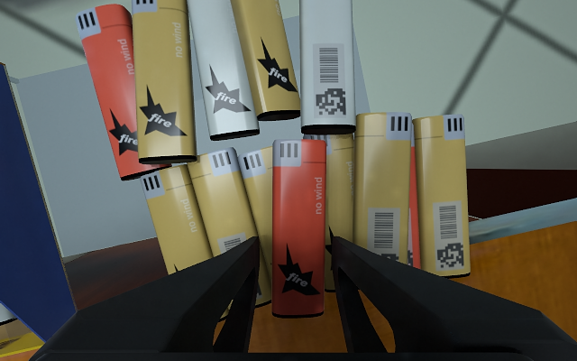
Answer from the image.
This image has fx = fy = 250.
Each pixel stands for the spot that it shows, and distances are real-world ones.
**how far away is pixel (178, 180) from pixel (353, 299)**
9.3 centimetres

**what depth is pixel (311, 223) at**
11.0 centimetres

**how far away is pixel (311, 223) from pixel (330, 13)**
9.5 centimetres

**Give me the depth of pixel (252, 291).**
9.5 centimetres

